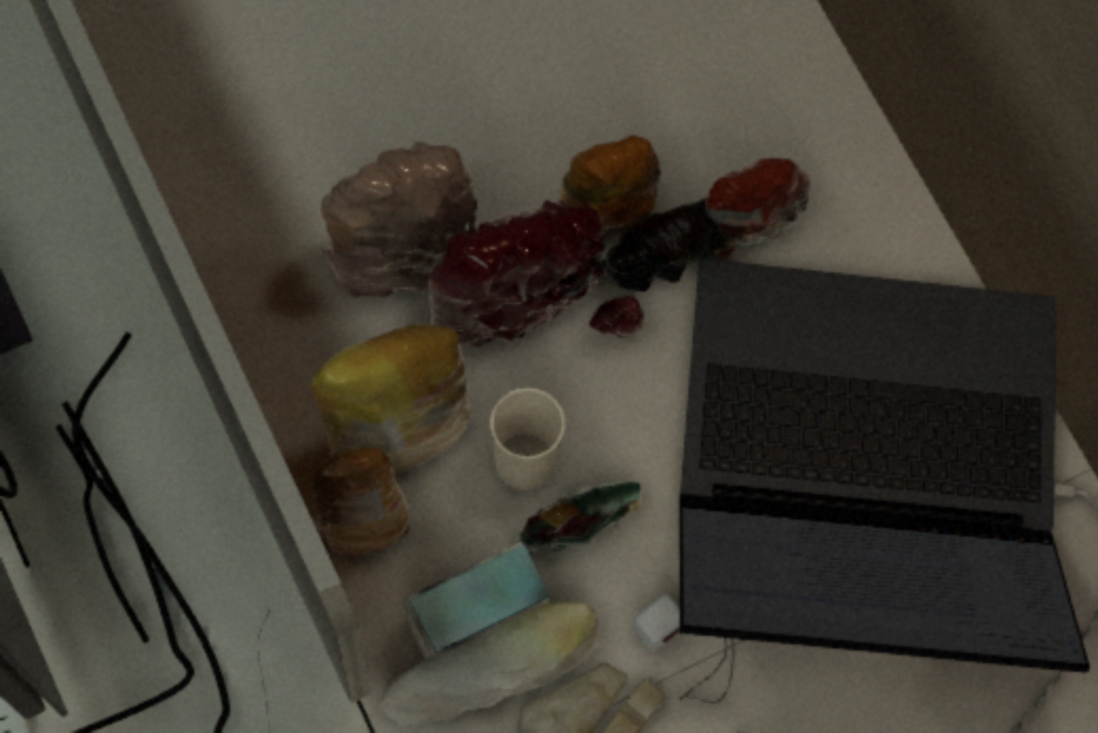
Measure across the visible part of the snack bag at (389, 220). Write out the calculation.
Physical size ≈ 13.6 cm
Edge pixels: (327, 231), (476, 207)
Apparent size = sqrt((476 - 327)^2 + (231 - 207)^2) = 151 px
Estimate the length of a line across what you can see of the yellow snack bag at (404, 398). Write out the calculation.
Physical size ≈ 12.6 cm
Edge pixels: (323, 421), (466, 381)
Apparent size = sqrt((466 - 323)^2 + (421 - 381)^2) = 148 px
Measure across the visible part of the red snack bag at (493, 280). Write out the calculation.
Physical size ≈ 16.6 cm
Edge pixels: (430, 301), (605, 246)
Apparent size = sqrt((605 - 430)^2 + (301 - 246)^2) = 183 px
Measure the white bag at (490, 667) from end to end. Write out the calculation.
Physical size ≈ 19.8 cm
Edge pixels: (388, 715), (597, 619)
Apparent size = sqrt((597 - 388)^2 + (715 - 619)^2) = 230 px
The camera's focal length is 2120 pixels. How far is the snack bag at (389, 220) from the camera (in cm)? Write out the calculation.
Distance from the camera = focal length * physical size / apparent size = 2120 * 13.6 / 151 = 190.9 cm
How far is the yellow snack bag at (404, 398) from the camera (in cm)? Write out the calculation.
Distance from the camera = focal length * physical size / apparent size = 2120 * 12.6 / 148 = 180.5 cm
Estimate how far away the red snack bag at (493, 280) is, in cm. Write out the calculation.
Distance from the camera = focal length * physical size / apparent size = 2120 * 16.6 / 183 = 192.3 cm
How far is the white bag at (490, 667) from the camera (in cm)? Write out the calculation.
Distance from the camera = focal length * physical size / apparent size = 2120 * 19.8 / 230 = 182.5 cm
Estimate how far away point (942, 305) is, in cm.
204.5
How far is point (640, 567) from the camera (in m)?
1.94
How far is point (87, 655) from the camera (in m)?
1.87
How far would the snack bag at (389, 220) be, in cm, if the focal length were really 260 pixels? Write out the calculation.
Distance from the camera = focal length * physical size / apparent size = 260 * 13.6 / 151 = 23.4 cm
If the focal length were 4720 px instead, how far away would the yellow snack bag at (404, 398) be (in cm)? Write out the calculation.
Distance from the camera = focal length * physical size / apparent size = 4720 * 12.6 / 148 = 401.8 cm
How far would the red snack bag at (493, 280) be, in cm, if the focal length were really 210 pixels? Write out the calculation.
Distance from the camera = focal length * physical size / apparent size = 210 * 16.6 / 183 = 19.0 cm
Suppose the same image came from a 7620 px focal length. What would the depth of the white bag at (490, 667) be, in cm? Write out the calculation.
Distance from the camera = focal length * physical size / apparent size = 7620 * 19.8 / 230 = 656.0 cm
